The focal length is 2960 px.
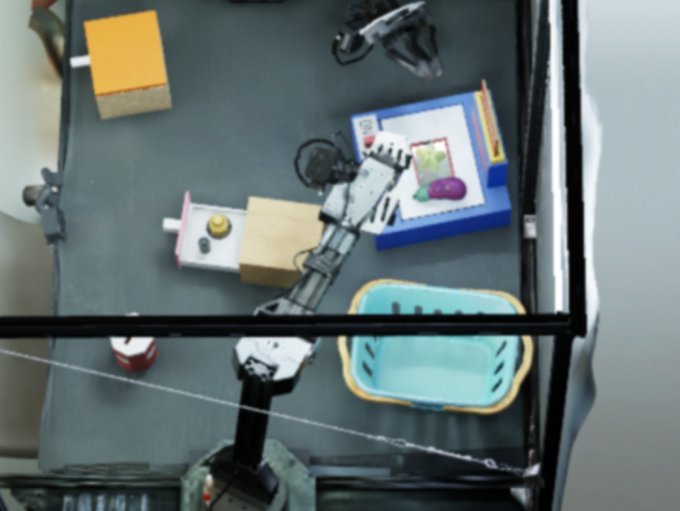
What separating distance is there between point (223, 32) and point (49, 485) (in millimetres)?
801

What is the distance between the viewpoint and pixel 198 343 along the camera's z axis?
181.20 inches

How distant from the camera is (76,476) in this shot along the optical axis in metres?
4.51

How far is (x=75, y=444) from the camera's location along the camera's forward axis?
14.935ft

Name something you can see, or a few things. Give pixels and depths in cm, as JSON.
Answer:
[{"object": "scanner", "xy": [415, 228], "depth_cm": 458.2}, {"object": "purple eggplant", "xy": [424, 194], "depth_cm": 457.3}]

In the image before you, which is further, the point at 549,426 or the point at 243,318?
the point at 549,426

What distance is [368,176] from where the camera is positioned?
424.6cm

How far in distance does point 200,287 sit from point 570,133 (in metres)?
1.41

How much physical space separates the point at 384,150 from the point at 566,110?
107.6 cm

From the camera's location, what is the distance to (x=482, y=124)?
4.52 meters

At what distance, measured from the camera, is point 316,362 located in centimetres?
458.8

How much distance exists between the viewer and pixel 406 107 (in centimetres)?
464.9

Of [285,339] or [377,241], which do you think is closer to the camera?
[285,339]

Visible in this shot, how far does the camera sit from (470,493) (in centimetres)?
451.2

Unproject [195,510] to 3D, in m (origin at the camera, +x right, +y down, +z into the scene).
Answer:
(-0.218, 0.386, 4.482)

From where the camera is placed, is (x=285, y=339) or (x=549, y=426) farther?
(x=285, y=339)

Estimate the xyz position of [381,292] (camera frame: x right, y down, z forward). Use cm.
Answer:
(6.4, 5.6, 450.0)

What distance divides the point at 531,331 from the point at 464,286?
137.8cm
